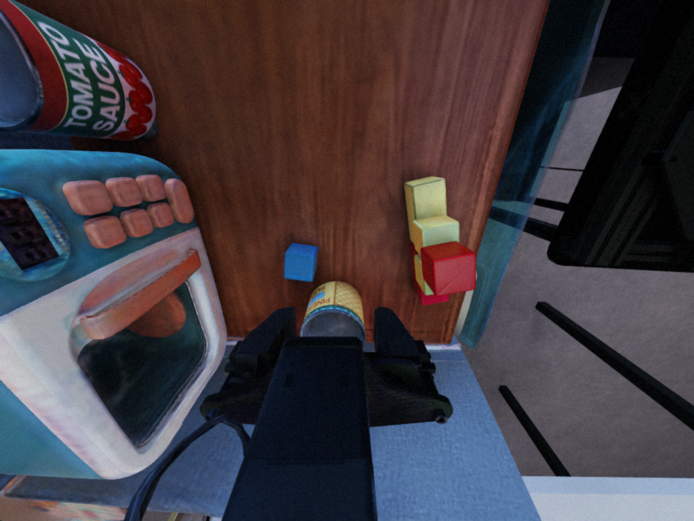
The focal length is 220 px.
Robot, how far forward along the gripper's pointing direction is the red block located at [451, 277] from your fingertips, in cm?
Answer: 1.5 centimetres
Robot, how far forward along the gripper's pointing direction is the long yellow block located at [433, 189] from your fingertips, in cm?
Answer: 7.5 centimetres
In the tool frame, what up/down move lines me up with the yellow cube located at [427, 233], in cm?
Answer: up: 4.1 centimetres
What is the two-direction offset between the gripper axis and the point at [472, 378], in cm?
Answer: right: 24.9 centimetres; down: 28.6 centimetres
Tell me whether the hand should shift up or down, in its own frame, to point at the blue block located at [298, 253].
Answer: up
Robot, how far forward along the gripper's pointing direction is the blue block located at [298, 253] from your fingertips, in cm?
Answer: 7.7 centimetres
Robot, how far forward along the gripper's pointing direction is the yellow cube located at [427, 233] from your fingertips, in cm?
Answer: 4.5 centimetres
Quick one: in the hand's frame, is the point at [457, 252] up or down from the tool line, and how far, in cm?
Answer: up: 3.5 centimetres
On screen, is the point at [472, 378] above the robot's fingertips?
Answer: no
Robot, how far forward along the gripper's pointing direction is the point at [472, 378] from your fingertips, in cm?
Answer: 16.9 centimetres
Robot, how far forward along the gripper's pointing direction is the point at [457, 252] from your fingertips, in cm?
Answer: 2.3 centimetres
